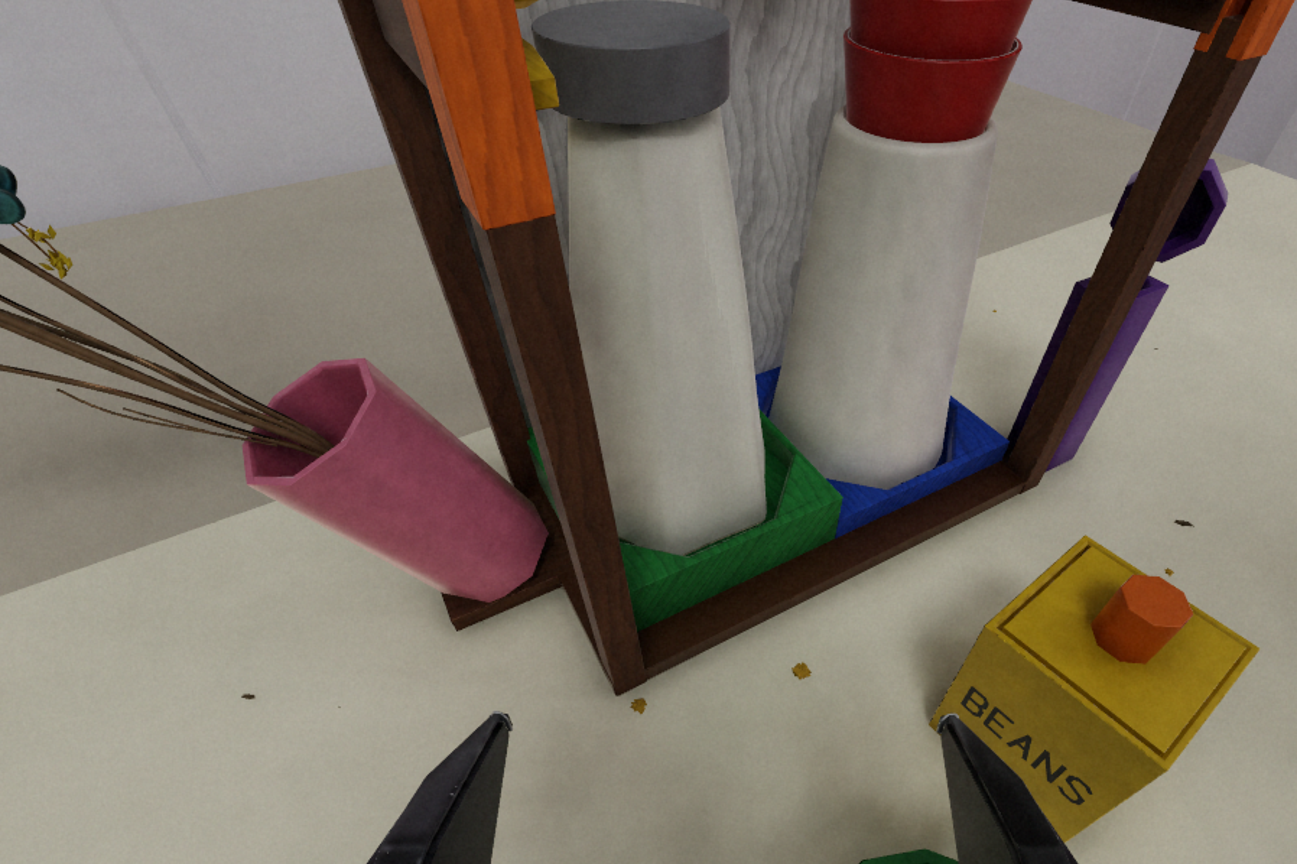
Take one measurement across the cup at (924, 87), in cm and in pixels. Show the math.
Real size ≈ 4.7 cm
Edge pixels: (845, 83), (1000, 92)
Size in the image = sqrt((1000 - 845)^2 + (92 - 83)^2) = 155 px
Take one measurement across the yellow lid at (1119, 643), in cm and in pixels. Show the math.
Real size ≈ 3.7 cm
Edge pixels: (1080, 694), (1168, 582)
Size in the image = sqrt((1168 - 1080)^2 + (694 - 582)^2) = 142 px
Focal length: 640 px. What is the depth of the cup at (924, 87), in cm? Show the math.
Depth = focal length * real size / size in the image = 640 * 4.7 / 155 = 19.4 cm
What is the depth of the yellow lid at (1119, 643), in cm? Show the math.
Depth = focal length * real size / size in the image = 640 * 3.7 / 142 = 16.7 cm
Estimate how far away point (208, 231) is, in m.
0.47
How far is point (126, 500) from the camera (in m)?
0.30
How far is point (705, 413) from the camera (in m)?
0.21
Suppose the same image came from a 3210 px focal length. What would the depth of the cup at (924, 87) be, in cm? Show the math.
Depth = focal length * real size / size in the image = 3210 * 4.7 / 155 = 97.3 cm
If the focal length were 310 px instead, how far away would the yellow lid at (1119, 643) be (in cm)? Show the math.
Depth = focal length * real size / size in the image = 310 * 3.7 / 142 = 8.1 cm
